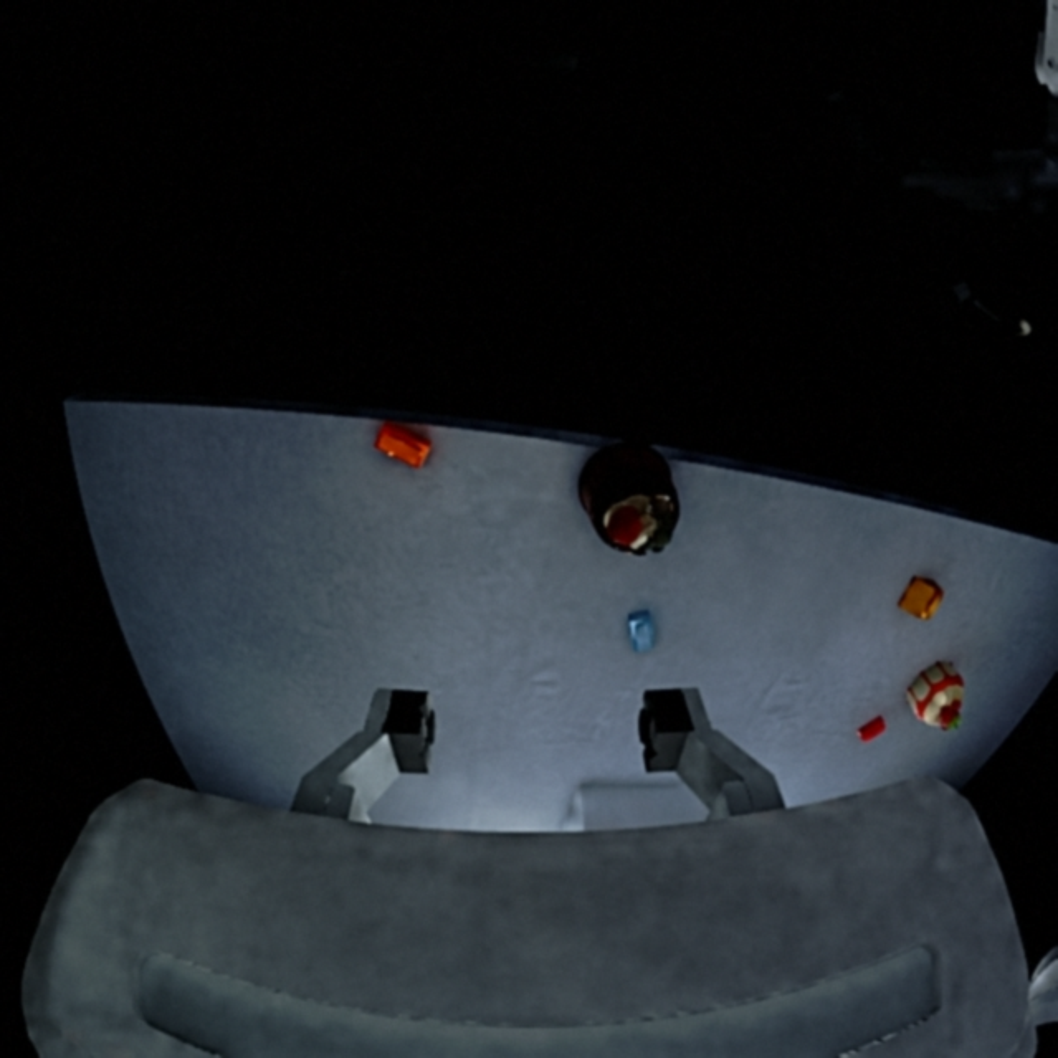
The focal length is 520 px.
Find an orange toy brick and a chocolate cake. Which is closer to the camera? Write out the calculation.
Orange toy brick: pixel (921, 599), depth ≈ 36.3 cm
Chocolate cake: pixel (632, 481), depth ≈ 27.8 cm
Depths: 27.8 < 36.3
Closer: chocolate cake
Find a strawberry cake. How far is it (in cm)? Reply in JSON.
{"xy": [928, 703], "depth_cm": 41.2}
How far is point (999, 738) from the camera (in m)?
0.532
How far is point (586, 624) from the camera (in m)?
0.384
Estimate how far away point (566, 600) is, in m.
0.373
